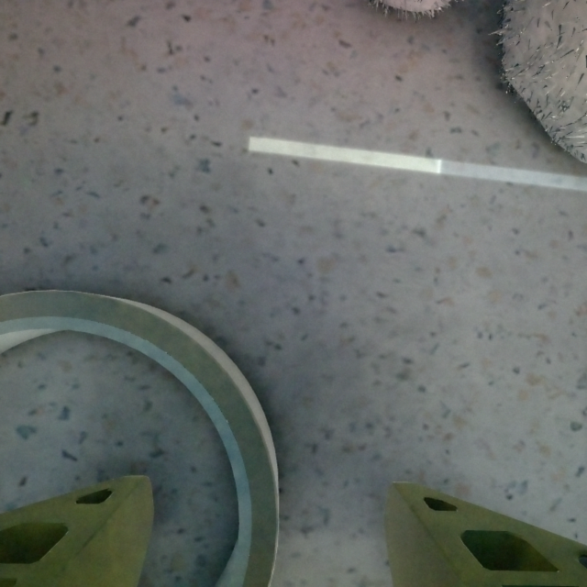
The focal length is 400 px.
What is the depth value of the pale ring at pixel [186, 346]?
A) 83 millimeters
B) 24 millimeters
C) 45 millimeters
D) 13 millimeters
A) 83 millimeters

Tell me if pixel [201, 192] is beyond 200 millimeters from the camera.
A) Yes
B) No
B) No

Please tell me the depth of pixel [33, 82] as seen from the camera.
A) 105 millimeters
B) 31 millimeters
C) 192 millimeters
D) 57 millimeters
A) 105 millimeters

how far away is pixel [421, 147] from the camera in this shot
A) 108 millimeters
B) 19 millimeters
C) 34 millimeters
D) 61 millimeters
A) 108 millimeters

Would pixel [238, 38] be more than 200 millimeters from the camera in this shot?
A) Yes
B) No
B) No

Depth of pixel [18, 125] from the viewer?
A) 104 millimeters
B) 223 millimeters
C) 152 millimeters
A) 104 millimeters

what is distance of pixel [110, 255] to the camera
A) 69 millimeters
B) 152 millimeters
C) 102 millimeters
D) 46 millimeters
C) 102 millimeters

Let me know whether pixel [171, 49] is farther from the camera than 200 millimeters.
A) No
B) Yes
A) No

